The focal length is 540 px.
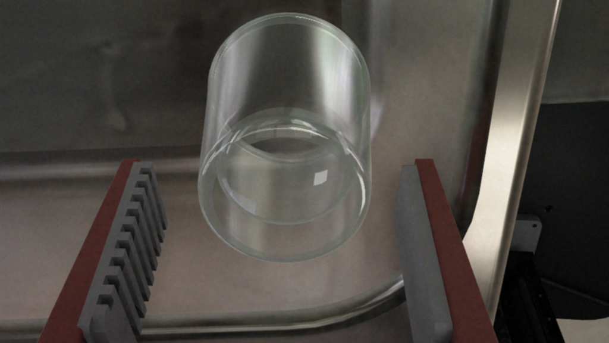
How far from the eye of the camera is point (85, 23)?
16.3cm

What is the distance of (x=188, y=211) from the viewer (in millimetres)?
181

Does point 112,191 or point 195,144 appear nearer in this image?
point 112,191

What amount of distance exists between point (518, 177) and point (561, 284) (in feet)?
2.794

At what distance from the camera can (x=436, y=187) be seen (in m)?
0.112

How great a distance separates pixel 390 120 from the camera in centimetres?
16.8

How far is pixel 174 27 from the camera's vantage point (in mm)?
164

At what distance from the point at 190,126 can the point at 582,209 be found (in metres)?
0.754

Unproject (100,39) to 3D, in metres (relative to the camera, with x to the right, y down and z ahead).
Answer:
(-0.062, -0.041, 0.166)

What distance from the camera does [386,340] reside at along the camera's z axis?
0.150 metres

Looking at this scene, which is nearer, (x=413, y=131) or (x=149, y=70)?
(x=413, y=131)

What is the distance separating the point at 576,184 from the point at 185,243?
28.75 inches

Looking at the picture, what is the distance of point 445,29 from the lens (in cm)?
12.1

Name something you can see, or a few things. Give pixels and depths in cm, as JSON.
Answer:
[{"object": "clear glass", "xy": [278, 106], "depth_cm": 11.9}]

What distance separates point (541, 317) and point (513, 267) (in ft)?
0.347

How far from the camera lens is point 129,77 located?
0.173 metres

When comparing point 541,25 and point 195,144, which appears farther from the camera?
point 195,144

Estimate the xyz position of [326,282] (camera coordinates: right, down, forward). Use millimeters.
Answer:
(6, 32, 155)
